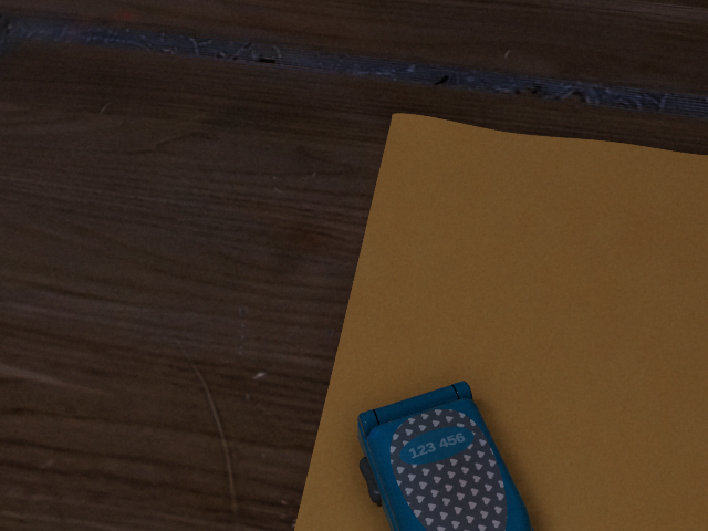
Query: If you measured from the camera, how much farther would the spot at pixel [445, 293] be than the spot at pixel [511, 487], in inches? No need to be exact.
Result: 3 inches
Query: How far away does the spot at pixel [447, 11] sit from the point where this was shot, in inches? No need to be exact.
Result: 22 inches
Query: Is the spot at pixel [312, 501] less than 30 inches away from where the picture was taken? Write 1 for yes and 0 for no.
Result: 1
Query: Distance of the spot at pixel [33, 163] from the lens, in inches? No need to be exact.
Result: 19 inches
